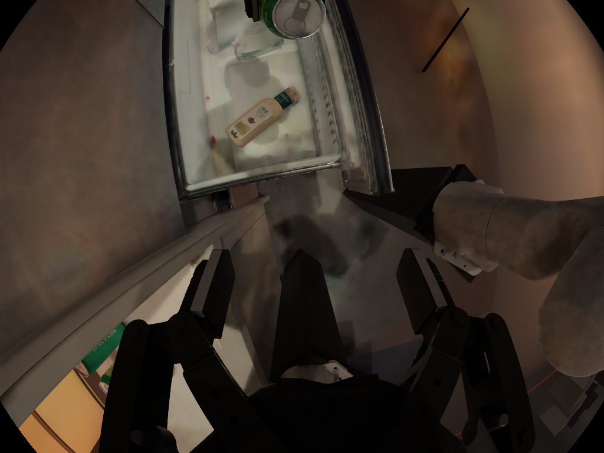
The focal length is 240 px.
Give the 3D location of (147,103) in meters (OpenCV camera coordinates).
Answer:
(-0.237, -0.189, 0.282)

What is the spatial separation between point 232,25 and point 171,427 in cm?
125.9

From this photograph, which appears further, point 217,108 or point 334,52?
point 217,108

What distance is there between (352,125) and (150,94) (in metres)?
0.350

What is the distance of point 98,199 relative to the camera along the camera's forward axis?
0.599 ft

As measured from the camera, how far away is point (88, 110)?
16.1cm

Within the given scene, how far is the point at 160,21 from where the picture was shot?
28.1 cm

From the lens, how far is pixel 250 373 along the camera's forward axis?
44.1cm

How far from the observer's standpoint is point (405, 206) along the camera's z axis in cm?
50.3

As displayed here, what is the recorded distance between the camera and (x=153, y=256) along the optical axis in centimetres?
27.4

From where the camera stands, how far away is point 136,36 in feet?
0.738

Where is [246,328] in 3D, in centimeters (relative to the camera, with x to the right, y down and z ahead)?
(-11.4, 21.0, 45.3)

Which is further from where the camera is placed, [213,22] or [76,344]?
[213,22]

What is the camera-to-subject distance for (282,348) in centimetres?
58.5

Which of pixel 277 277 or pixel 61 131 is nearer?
pixel 61 131

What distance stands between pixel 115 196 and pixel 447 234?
1.635 feet

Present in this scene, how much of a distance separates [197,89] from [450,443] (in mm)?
711
